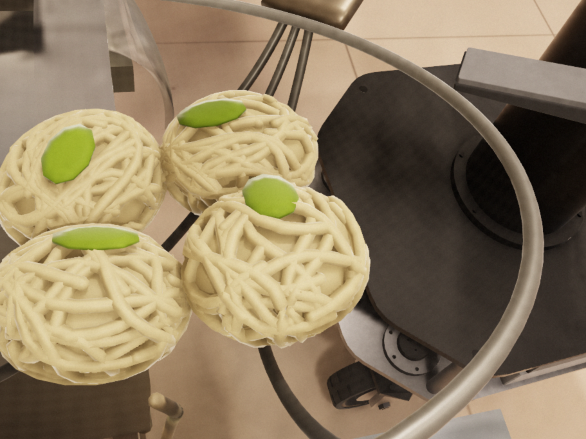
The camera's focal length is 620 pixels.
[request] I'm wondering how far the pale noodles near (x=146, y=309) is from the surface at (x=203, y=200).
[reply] The distance is about 5.4 cm.
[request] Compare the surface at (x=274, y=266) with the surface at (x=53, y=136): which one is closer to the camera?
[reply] The nearer one is the surface at (x=274, y=266).
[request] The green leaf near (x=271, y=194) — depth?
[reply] Maybe 16.8 cm.
